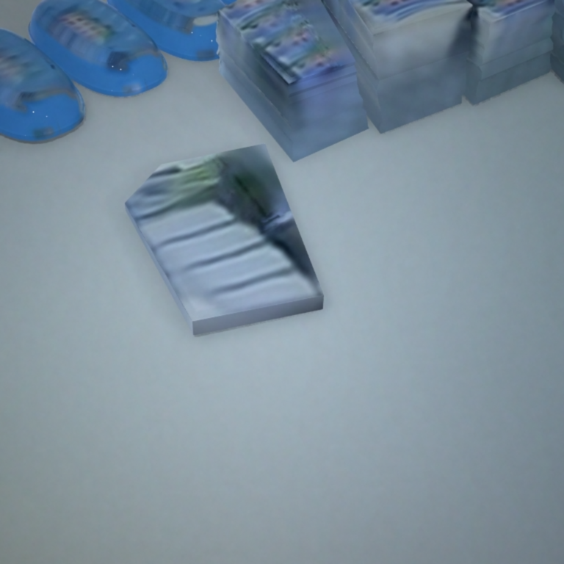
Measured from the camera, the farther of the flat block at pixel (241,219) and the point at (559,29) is the point at (559,29).
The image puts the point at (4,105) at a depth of 53.3 cm.
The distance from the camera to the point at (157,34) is 60.5 cm.
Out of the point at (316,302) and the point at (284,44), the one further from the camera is the point at (284,44).
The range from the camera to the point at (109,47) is 57.0 cm.
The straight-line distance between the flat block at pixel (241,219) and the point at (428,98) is 14.7 cm.
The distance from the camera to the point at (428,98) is 55.3 cm.
